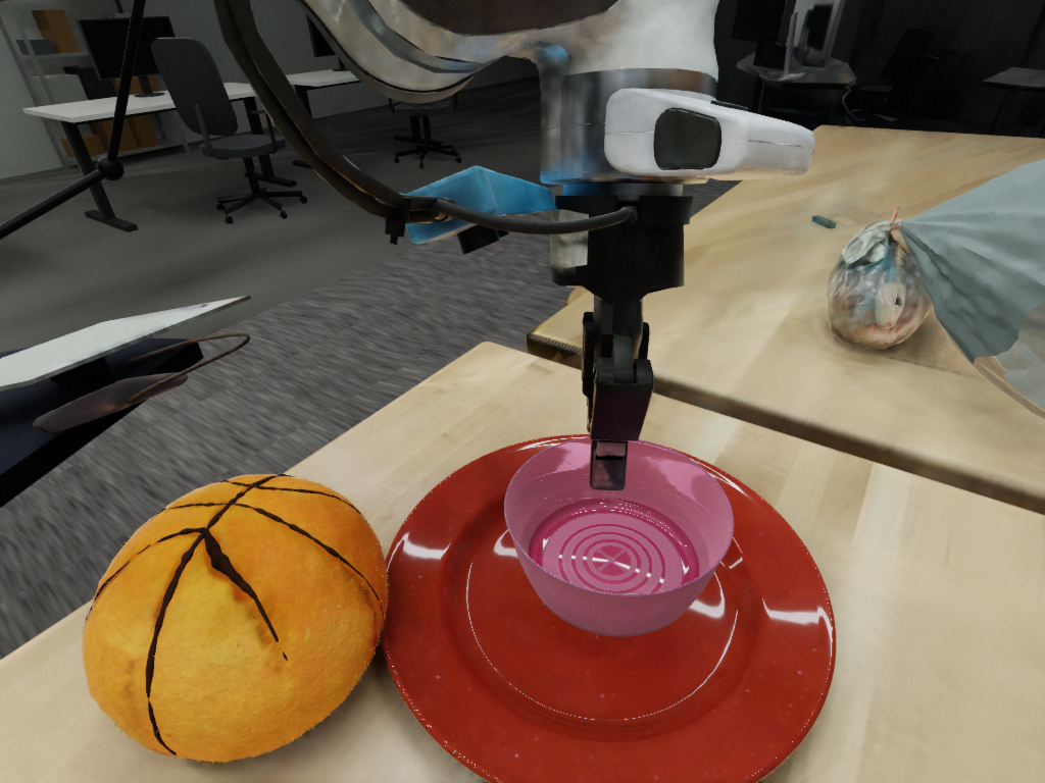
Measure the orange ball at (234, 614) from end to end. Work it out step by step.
Physical span ≈ 12.5 cm
Endpoints: (161, 509), (312, 727)
Span in pixels = √((312 - 161)² + (727 - 509)²) = 265 px
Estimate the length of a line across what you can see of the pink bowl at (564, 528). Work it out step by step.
Physical span ≈ 11.8 cm
Endpoints: (516, 472), (705, 587)
Span in pixels = √((705 - 516)² + (587 - 472)²) = 221 px
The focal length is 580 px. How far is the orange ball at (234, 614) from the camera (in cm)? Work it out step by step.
Depth = focal length · physical span / span in pixels = 580 · 12.5 / 265 = 27.4 cm
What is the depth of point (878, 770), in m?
0.275
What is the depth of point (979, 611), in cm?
34.6
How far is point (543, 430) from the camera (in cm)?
50.5
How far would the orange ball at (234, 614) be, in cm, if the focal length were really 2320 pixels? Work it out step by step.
Depth = focal length · physical span / span in pixels = 2320 · 12.5 / 265 = 109.4 cm
